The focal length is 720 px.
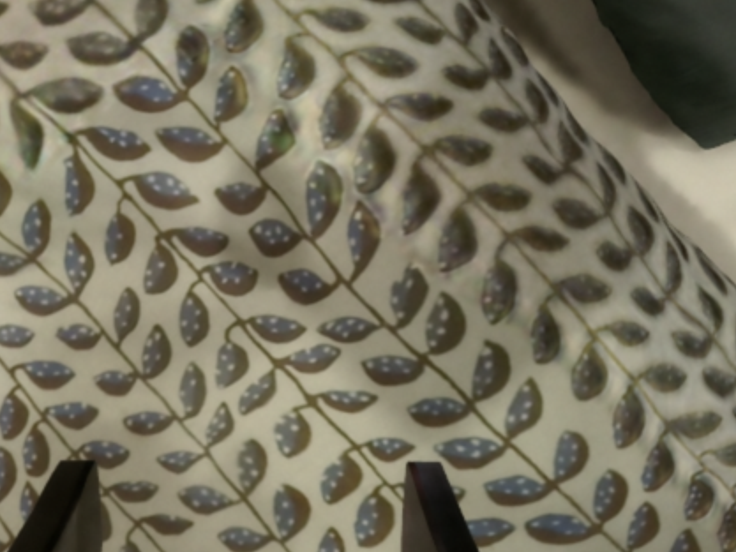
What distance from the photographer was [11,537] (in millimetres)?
271

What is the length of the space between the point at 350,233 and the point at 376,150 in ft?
0.10

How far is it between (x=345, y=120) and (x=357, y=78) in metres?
0.01

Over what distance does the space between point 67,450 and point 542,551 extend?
173mm

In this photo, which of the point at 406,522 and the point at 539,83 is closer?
the point at 406,522

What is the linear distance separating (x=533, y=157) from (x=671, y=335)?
0.08m

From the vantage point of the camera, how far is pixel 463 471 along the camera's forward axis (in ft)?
0.83

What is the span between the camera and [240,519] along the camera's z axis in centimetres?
26.5

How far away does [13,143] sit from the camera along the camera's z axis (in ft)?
0.77

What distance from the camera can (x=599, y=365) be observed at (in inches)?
10.07

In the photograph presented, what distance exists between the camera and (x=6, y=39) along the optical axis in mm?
225

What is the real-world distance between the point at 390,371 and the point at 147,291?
9.0 cm

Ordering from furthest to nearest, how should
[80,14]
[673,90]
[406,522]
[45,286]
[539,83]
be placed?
[673,90], [539,83], [45,286], [80,14], [406,522]

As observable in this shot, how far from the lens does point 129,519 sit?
10.55 inches

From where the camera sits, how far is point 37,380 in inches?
10.25

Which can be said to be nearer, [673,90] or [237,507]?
[237,507]

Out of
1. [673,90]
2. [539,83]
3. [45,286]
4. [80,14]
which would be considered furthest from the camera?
[673,90]

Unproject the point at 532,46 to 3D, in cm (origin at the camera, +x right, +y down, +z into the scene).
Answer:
(8.4, -11.9, 37.7)

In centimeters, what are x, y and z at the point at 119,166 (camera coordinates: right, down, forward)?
(-8.6, -3.8, 23.6)

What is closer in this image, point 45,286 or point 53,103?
point 53,103

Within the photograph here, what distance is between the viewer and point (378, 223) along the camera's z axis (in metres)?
0.24

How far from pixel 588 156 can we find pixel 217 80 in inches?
5.48

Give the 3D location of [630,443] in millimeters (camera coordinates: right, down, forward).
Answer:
(88, 56, 261)
